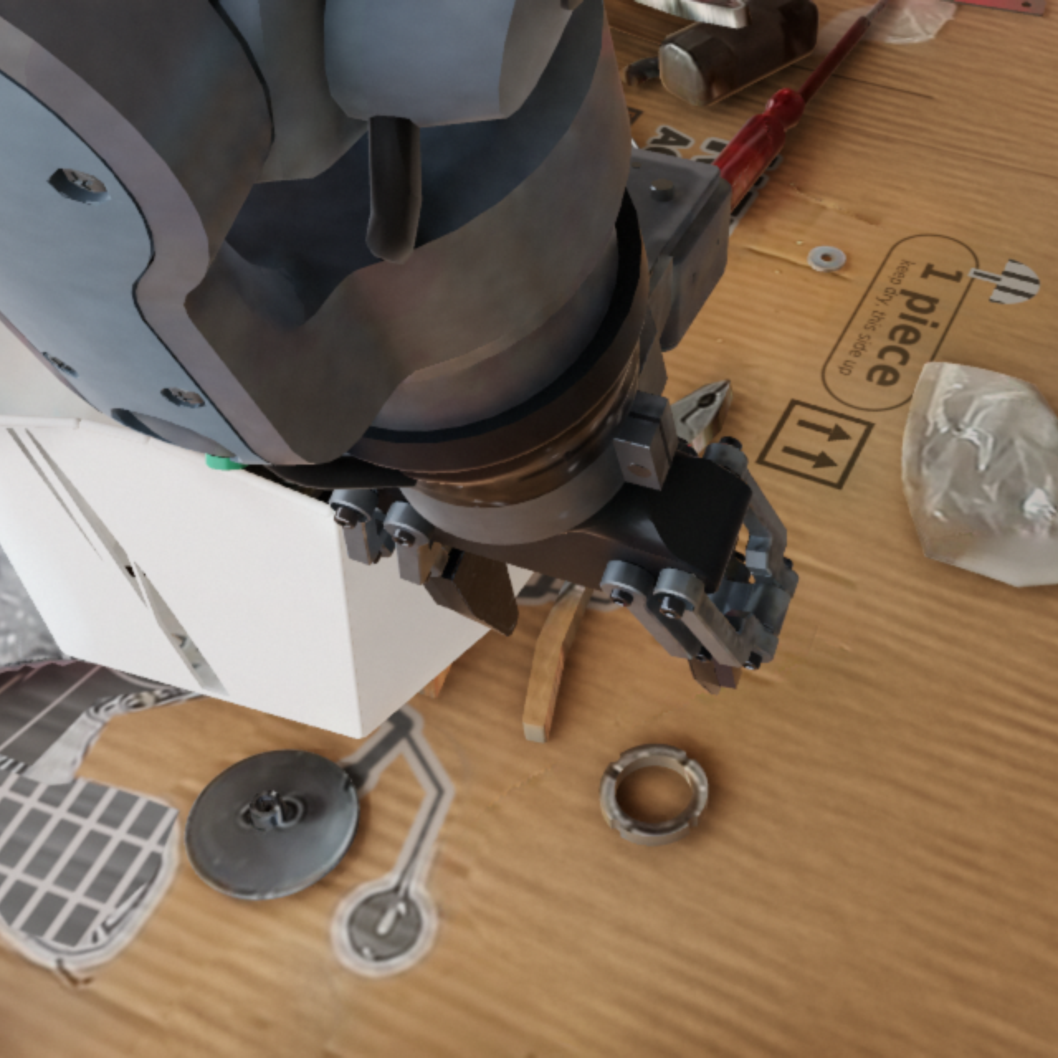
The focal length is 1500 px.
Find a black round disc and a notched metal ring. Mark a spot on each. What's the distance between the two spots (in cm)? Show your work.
Black round disc: pixel (242, 848), depth: about 51.8 cm
Notched metal ring: pixel (627, 766), depth: about 54.3 cm
Difference in the image plane: about 13.4 cm
Depth difference = 54.3 - 51.8 = 2.5 cm
Straight-line distance = sqrt(difference in the image plane^2 + depth difference^2) = sqrt(13.4^2 + 2.5^2) = 13.6 cm
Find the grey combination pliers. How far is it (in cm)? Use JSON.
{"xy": [571, 619], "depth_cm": 58.3}
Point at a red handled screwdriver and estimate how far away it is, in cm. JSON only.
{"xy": [744, 167], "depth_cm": 76.3}
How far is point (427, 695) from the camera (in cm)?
56.9
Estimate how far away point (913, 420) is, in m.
0.666
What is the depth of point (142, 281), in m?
0.153
